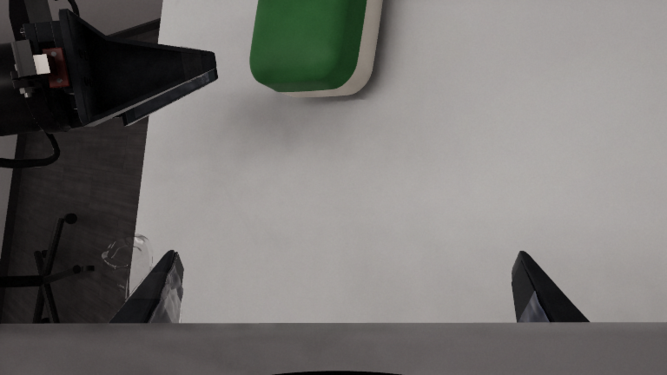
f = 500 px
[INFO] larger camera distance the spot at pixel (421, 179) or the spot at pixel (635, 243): the spot at pixel (421, 179)
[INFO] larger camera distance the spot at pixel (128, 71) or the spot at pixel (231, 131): the spot at pixel (231, 131)
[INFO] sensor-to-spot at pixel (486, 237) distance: 291 mm
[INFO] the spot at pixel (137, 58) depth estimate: 297 mm
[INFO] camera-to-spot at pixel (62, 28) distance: 261 mm
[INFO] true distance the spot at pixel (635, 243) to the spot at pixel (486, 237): 76 mm
